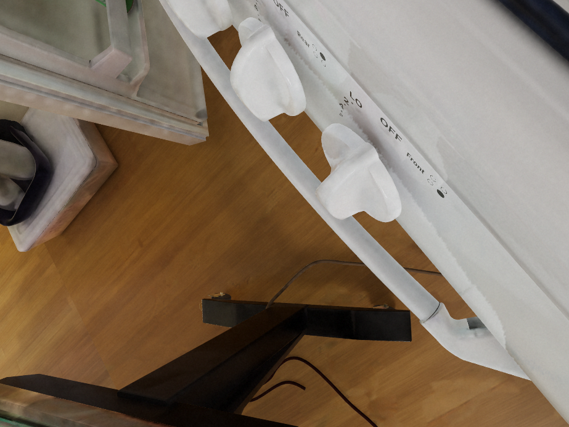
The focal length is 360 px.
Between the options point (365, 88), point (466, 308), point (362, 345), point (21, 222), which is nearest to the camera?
point (365, 88)

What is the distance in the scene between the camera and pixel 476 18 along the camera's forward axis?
0.090m

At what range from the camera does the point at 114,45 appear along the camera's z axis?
0.722 metres

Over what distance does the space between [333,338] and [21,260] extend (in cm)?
156.6

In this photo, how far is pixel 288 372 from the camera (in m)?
1.151

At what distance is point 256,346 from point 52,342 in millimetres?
1422

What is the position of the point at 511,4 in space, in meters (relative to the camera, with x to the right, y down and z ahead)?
(0.056, -0.051, 0.087)

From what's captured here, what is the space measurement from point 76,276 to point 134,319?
373mm

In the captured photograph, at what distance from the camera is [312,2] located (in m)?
0.122

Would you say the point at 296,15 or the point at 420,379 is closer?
the point at 296,15

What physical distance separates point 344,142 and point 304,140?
0.987 metres

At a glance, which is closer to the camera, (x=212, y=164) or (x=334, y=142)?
(x=334, y=142)

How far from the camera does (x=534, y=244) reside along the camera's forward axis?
96 mm

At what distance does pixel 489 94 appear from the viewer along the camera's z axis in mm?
90

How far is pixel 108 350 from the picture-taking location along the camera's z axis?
1511 mm

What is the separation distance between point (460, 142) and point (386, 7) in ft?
0.143

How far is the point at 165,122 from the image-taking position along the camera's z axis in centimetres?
98.7

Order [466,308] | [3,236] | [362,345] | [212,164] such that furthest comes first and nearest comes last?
[3,236] > [212,164] > [362,345] > [466,308]

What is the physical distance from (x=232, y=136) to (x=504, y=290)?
1.153m

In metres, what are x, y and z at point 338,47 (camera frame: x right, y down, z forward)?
(0.019, -0.058, 0.125)

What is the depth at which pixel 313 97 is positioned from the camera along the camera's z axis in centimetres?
19.9

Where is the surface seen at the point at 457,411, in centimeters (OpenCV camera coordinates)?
(44.9, 51.4, 94.0)
